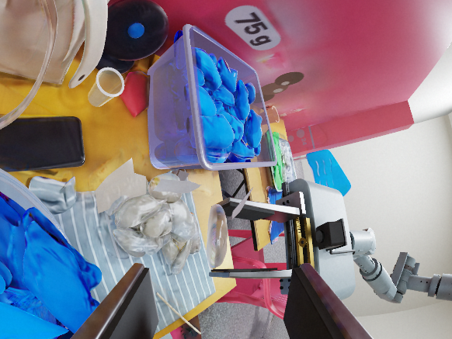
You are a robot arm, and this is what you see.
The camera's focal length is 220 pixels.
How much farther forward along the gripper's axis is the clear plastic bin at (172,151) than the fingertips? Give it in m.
0.272 m

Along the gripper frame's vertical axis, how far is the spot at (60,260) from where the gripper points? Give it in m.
down 0.043 m

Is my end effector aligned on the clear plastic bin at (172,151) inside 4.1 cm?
no

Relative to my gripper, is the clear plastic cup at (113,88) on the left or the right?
left

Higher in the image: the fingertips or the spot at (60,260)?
the spot at (60,260)

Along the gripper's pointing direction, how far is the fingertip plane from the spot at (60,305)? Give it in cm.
5.4 cm

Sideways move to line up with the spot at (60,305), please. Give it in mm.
left 151 mm

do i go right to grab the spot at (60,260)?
no

